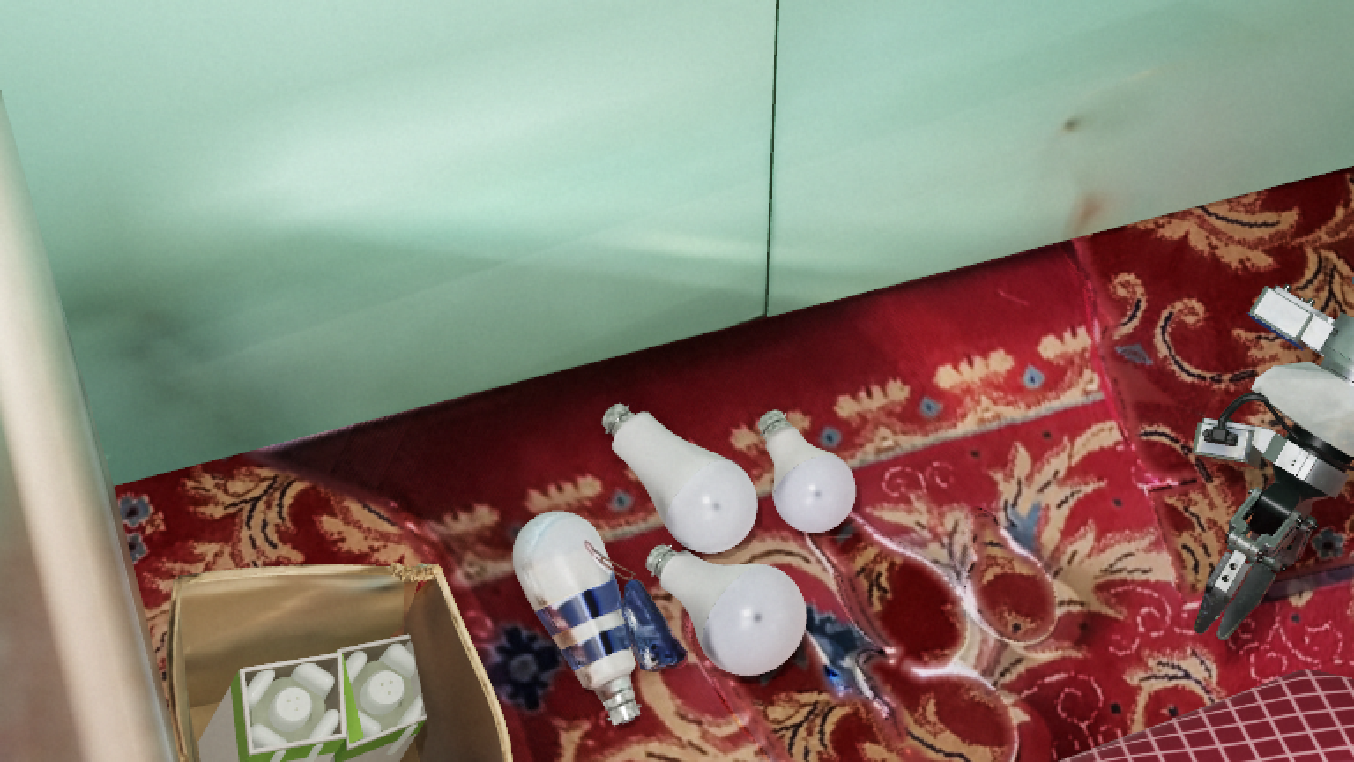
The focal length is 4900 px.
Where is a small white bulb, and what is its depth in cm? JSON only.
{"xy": [799, 477], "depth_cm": 353.0}
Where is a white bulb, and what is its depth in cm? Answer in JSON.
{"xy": [577, 604], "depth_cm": 350.0}
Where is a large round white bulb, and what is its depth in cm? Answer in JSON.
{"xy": [764, 635], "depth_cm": 347.5}
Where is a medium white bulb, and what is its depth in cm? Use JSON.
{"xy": [699, 517], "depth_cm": 351.5}
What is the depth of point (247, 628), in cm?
338.6
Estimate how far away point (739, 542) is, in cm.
354.8
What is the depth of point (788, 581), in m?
3.499
